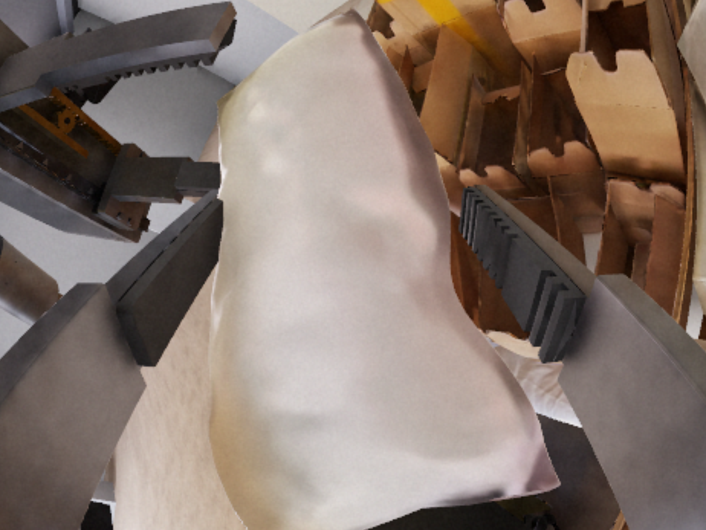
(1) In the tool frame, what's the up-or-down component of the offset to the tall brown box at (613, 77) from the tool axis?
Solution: It's 64 mm up.
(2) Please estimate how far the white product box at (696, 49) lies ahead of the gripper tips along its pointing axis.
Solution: Close to 130 mm.
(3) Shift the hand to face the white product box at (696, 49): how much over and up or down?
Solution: Move 276 mm right and 109 mm up.
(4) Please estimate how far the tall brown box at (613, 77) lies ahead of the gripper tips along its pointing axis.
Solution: Something like 156 mm.
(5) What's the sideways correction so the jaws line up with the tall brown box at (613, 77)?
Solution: My estimate is 203 mm right.
